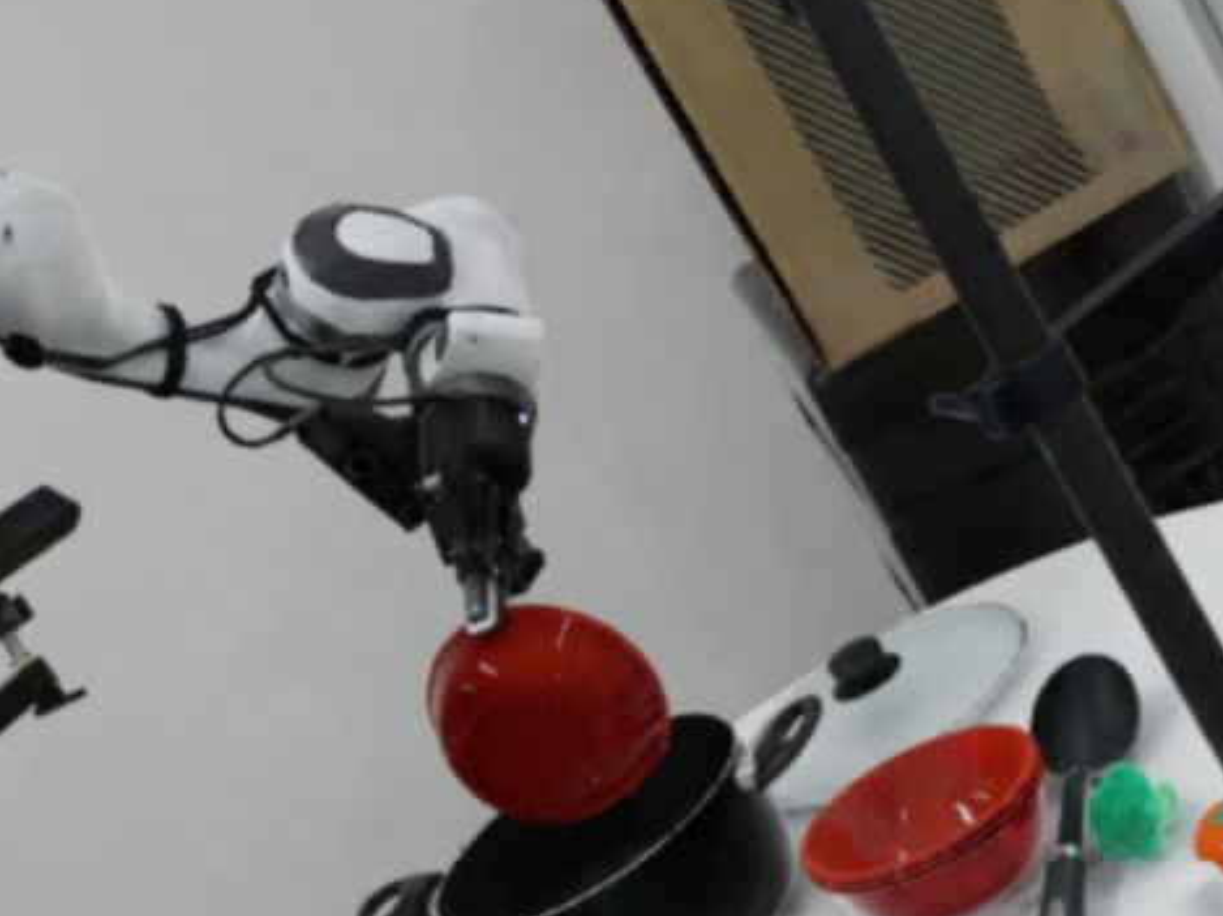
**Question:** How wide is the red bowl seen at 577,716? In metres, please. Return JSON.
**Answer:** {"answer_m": 0.15}

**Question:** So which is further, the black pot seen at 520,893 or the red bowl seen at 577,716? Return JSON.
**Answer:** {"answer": "black pot"}

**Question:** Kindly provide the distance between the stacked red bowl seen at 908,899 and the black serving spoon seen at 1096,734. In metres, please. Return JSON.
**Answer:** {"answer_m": 0.22}

